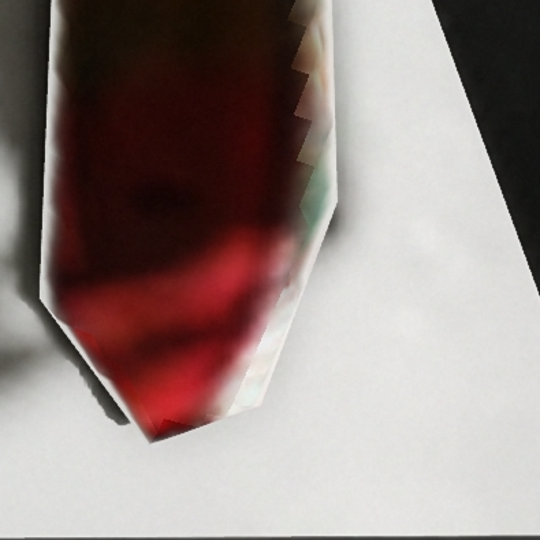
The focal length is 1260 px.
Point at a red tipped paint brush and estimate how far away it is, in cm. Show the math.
Location: (178, 140)
Edges: (45, 155), (335, 155)
Span in pixels = 335 - 45 = 290 px
True span: about 2.8 cm
Distance from the camera = focal length * true span / span in pixels = 1260 * 2.8 / 290 = 12.2 cm
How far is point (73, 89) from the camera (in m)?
0.12
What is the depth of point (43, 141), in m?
0.13
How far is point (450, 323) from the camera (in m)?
0.14
